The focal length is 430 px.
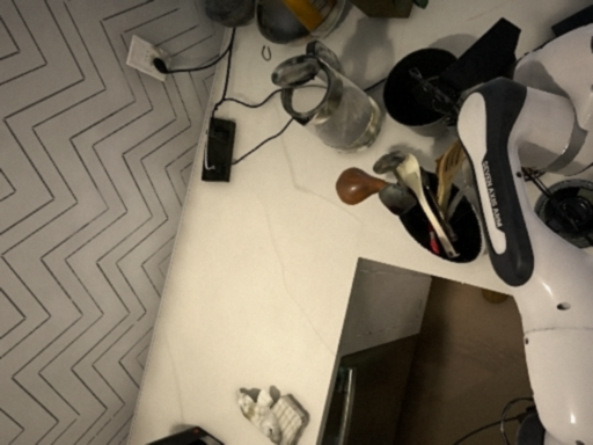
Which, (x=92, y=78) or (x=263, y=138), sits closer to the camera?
(x=92, y=78)

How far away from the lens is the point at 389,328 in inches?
54.88

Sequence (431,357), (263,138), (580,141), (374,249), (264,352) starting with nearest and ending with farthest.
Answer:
(580,141) → (374,249) → (264,352) → (263,138) → (431,357)

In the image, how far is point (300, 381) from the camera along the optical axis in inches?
42.45

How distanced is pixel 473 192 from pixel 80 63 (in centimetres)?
96.6

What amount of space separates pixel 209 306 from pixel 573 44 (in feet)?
3.52

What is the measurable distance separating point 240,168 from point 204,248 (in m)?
0.27

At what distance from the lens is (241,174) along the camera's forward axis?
1.27m

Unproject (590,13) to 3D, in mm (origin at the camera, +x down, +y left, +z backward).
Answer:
(-399, -560, -815)

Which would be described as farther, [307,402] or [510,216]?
[307,402]

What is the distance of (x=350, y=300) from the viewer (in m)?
1.04

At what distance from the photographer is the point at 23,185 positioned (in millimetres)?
983

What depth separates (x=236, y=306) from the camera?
1.22 metres

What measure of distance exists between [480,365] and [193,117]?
4.669 feet

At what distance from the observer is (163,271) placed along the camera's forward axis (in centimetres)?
137.0

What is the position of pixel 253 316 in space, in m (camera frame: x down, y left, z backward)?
(0.262, 0.120, -1.183)

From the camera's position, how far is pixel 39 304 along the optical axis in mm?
1066
